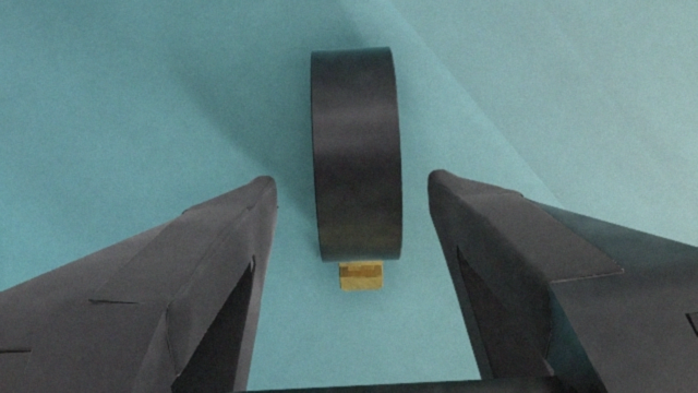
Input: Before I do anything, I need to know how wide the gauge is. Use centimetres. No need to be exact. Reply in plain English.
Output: To fit around the gauge, the fingers should spread 2 centimetres.
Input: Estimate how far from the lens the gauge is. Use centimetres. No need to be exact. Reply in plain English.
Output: In camera coordinates, the gauge has a depth of 16 centimetres.
